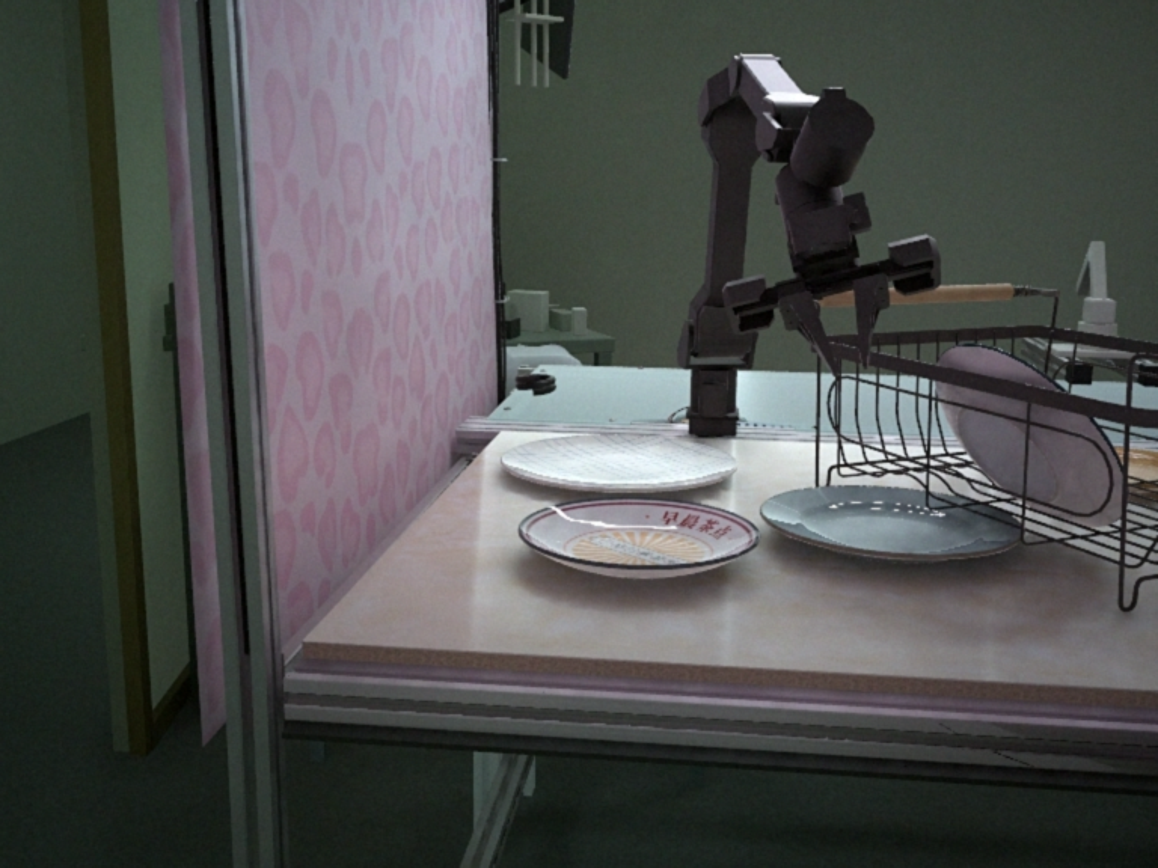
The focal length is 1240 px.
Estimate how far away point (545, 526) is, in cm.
105.6
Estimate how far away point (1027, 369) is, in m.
0.980
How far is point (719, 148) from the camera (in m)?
1.392
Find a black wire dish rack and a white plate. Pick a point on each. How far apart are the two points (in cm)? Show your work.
Black wire dish rack: pixel (1020, 392), depth ≈ 97.4 cm
White plate: pixel (593, 547), depth ≈ 103.7 cm
Offset in the image plane ≈ 35.9 cm
Depth offset = 103.7 − 97.4 = 6.3 cm
Distance = √(offset in the image plane² + depth offset²) = √(35.9² + 6.3²) = 36.4 cm
